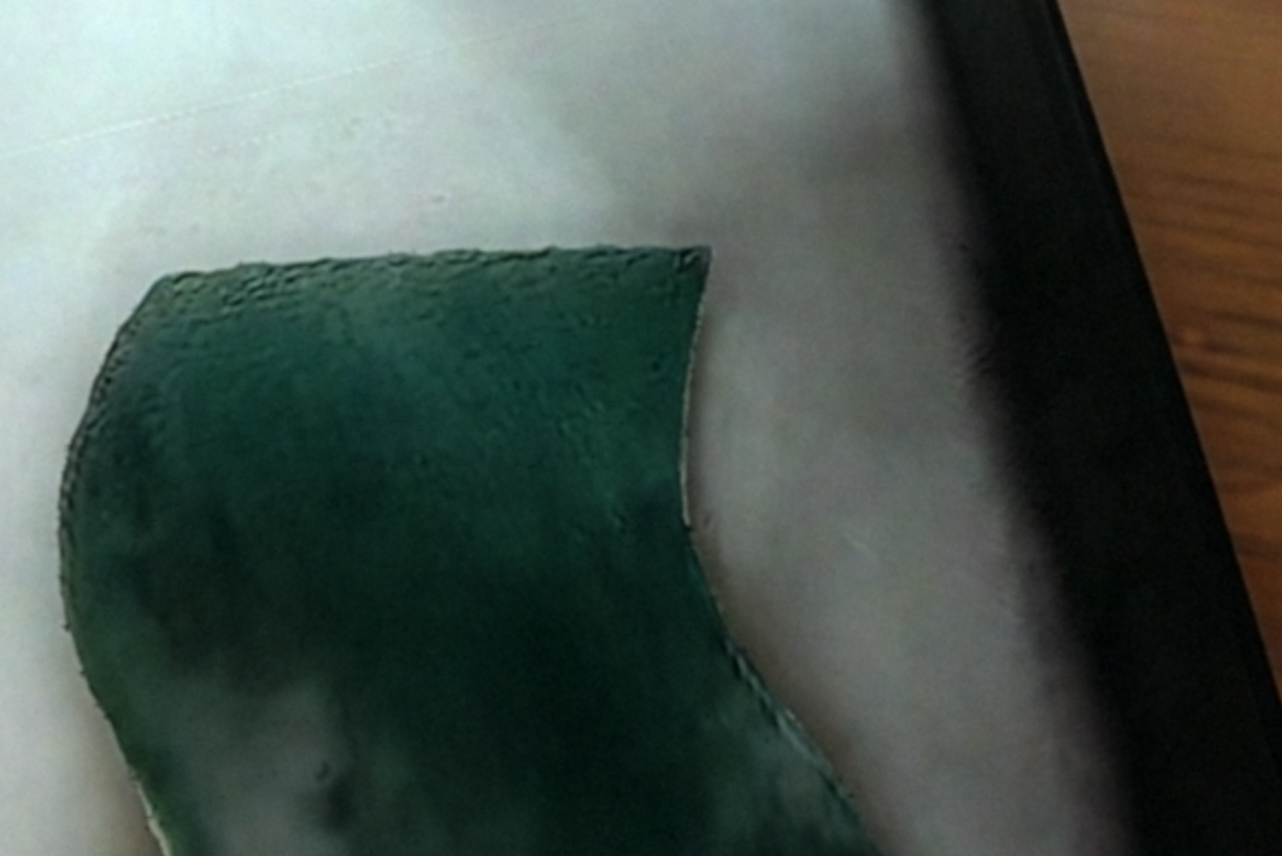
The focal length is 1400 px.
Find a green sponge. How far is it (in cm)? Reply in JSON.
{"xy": [608, 821], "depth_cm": 12.5}
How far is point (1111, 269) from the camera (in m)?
0.151
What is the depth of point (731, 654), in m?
0.134
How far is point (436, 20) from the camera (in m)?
0.201
